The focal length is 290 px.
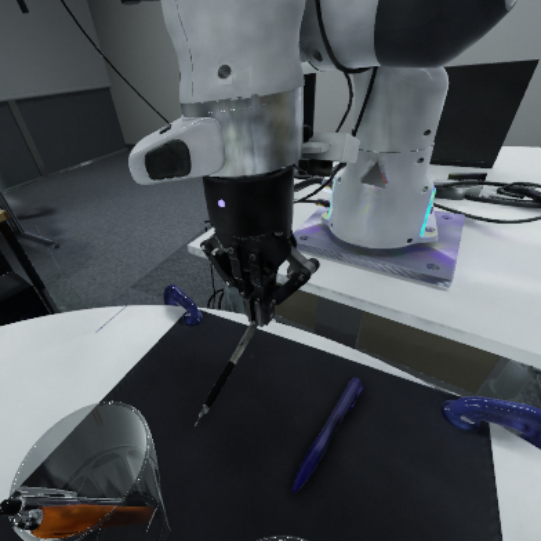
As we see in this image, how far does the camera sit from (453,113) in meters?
0.781

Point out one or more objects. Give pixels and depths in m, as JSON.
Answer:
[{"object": "blue curved tube", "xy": [520, 417], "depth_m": 0.293}, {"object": "purple pen", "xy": [313, 460], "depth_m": 0.266}, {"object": "silver black pen", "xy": [214, 392], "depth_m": 0.283}]

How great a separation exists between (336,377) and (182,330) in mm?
212

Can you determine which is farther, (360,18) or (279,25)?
(360,18)

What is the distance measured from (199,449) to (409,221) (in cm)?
41.2

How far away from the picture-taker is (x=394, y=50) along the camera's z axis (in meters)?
0.192

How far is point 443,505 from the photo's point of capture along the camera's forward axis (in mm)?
254

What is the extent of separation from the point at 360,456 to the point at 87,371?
0.330 metres

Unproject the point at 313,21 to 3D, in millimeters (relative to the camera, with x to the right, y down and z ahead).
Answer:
(24, -163, 198)

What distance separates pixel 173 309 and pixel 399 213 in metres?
0.371

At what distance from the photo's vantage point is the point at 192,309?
0.409m

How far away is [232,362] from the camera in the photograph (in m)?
0.299

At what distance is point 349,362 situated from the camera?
365 mm

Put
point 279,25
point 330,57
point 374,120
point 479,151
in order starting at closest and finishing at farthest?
point 279,25, point 330,57, point 374,120, point 479,151

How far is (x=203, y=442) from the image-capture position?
28.3 cm

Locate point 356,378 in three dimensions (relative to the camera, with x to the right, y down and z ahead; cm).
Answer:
(8.6, 12.0, 33.4)

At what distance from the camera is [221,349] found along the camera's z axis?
378 mm
